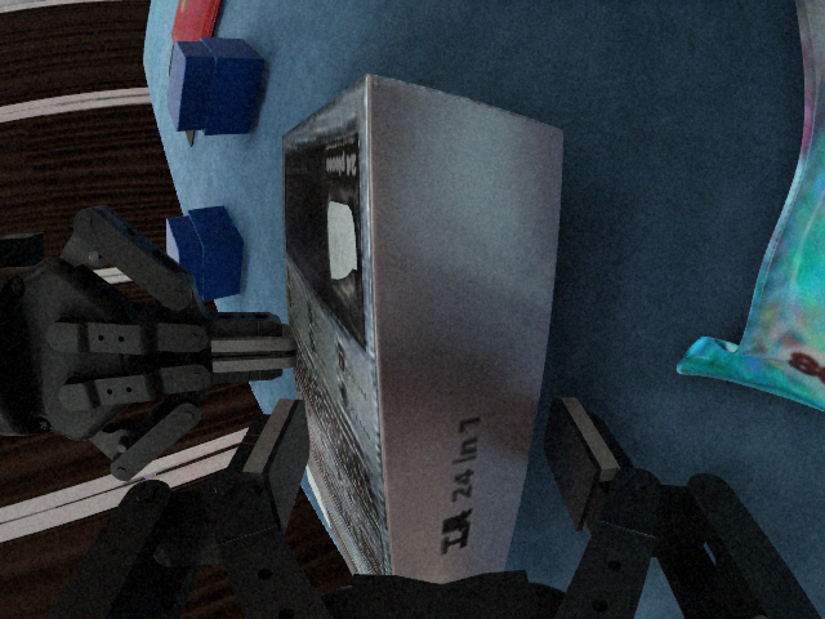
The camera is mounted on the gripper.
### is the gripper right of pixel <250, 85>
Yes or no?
Yes.

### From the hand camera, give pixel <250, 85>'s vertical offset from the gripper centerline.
Target offset 14.2 cm up.

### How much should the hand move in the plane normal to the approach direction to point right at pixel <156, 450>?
Shift 12.0 cm left and 3.7 cm down.

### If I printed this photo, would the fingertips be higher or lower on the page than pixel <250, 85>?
The fingertips are lower in the photo.

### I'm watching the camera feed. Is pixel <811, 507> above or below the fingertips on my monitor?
In the image, pixel <811, 507> is below the fingertips.

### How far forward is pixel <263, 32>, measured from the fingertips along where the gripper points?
19.4 cm ahead.

